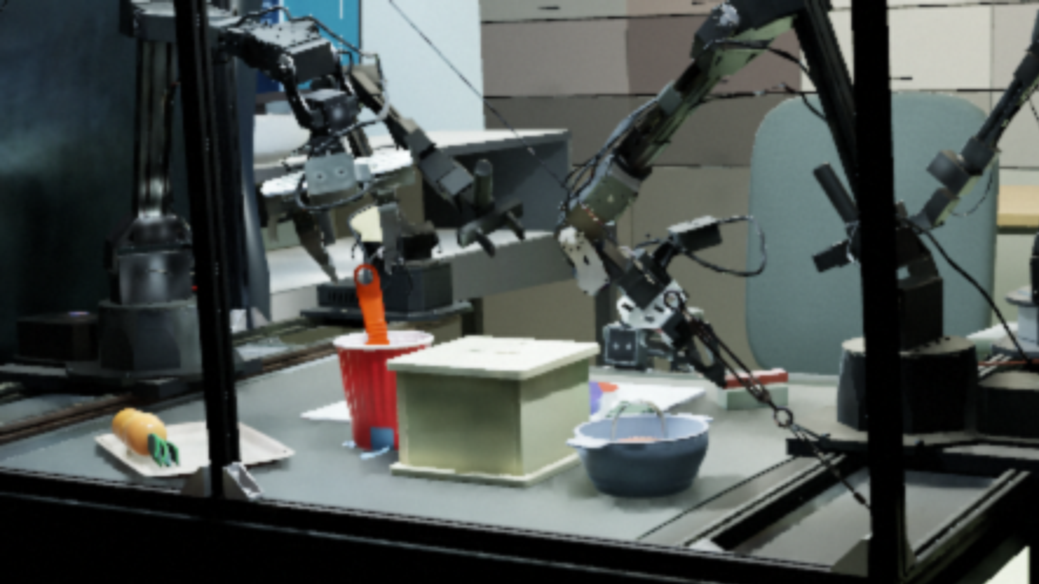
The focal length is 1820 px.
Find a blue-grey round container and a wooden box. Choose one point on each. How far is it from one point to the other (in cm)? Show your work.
Blue-grey round container: pixel (629, 470), depth ≈ 157.6 cm
Wooden box: pixel (460, 425), depth ≈ 167.3 cm
Difference in the image plane ≈ 15.8 cm
Depth difference = 167.3 − 157.6 = 9.7 cm
Total distance = √(difference in the image plane² + depth difference²) = √(15.8² + 9.7²) = 18.5 cm
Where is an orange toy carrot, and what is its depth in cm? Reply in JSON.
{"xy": [151, 437], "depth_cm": 178.2}
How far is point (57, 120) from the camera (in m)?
2.280
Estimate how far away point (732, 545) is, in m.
1.435
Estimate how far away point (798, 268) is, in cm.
309.8
